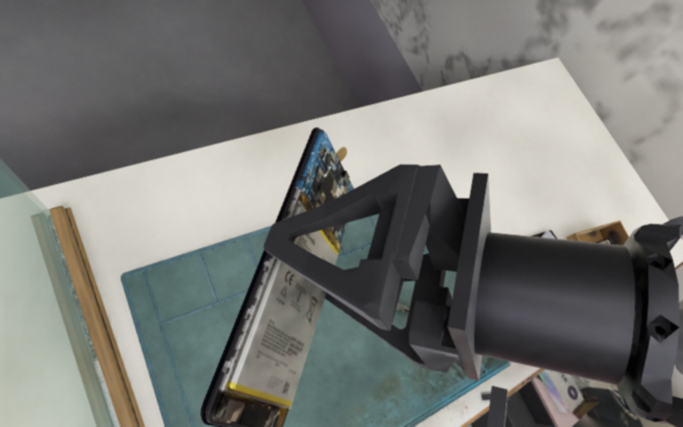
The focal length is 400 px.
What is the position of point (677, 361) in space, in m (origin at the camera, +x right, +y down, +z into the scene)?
(0.139, 0.061, 0.166)

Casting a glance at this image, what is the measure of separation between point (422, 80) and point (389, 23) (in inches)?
10.38

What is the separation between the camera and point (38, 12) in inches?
60.72

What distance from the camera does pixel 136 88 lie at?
1.553m

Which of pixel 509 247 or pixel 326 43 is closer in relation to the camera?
pixel 509 247

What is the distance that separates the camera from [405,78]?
151.8 centimetres

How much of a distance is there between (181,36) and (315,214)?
181.2 centimetres

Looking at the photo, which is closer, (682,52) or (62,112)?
(682,52)

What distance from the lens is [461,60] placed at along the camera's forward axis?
4.141ft

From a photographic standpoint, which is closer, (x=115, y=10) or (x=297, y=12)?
(x=115, y=10)

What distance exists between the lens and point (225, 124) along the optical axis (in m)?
1.614

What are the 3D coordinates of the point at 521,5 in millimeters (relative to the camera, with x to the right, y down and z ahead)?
(466, -537, 1038)

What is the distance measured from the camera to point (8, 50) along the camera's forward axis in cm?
145.6

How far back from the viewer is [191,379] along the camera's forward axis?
0.506 metres

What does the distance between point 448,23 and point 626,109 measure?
1.937ft

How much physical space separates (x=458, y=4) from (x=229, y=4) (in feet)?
3.683

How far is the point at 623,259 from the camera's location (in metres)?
0.155

